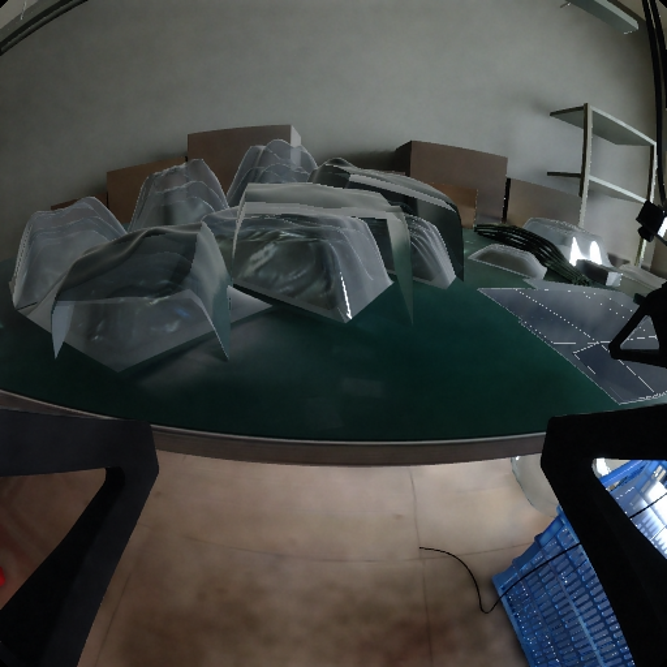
What's the distance to the blue plastic crate @ <516, 563> from the camera position (centimetres)? Roughly is fine.
56
What's the distance to the point at <134, 371> from the camera position (centimetres)? Roughly is fine.
23
What's the distance to the point at <440, 364> from the camera position (centimetres)? Roughly is fine.
25
What's the distance to the point at <378, 440> from the camera position (centimetres)? Roughly is fine.
18
What's the distance to the point at <257, 563> from the camera position (centimetres)? Roughly is fine.
70
What's the distance to the point at <485, 381> from the camera position (centimetres)? Roughly is fine.
23
